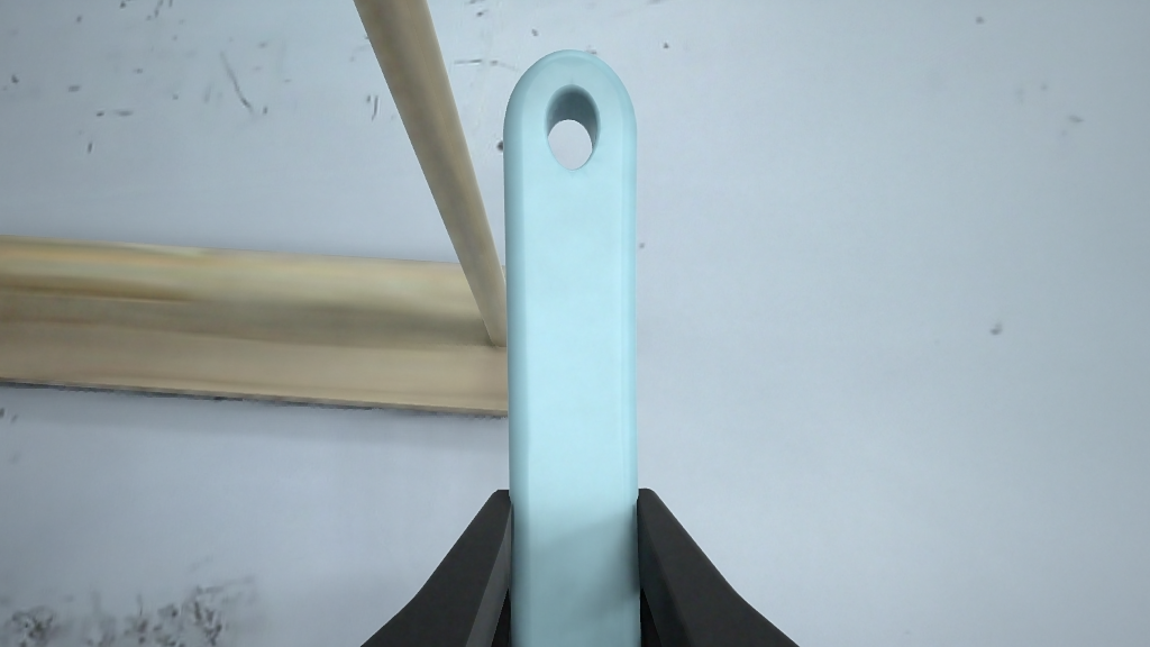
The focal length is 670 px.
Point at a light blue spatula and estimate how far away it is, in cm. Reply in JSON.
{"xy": [574, 461], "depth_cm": 9.9}
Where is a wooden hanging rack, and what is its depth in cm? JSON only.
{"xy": [437, 334], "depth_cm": 34.1}
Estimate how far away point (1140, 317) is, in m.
0.362
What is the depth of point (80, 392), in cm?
35.0
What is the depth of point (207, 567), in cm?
31.9
